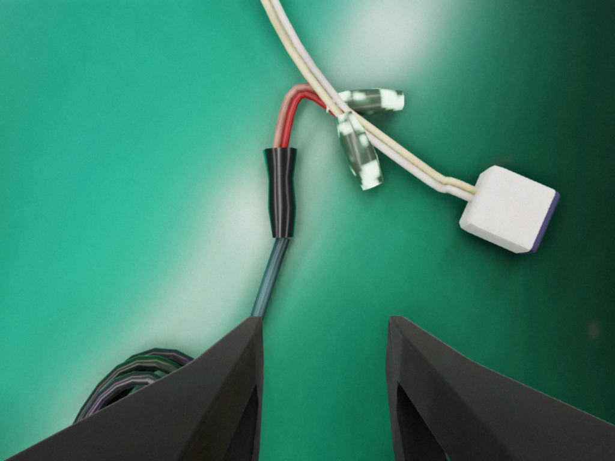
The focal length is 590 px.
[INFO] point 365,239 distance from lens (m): 0.172
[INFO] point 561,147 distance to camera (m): 0.174
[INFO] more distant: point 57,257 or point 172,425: point 57,257
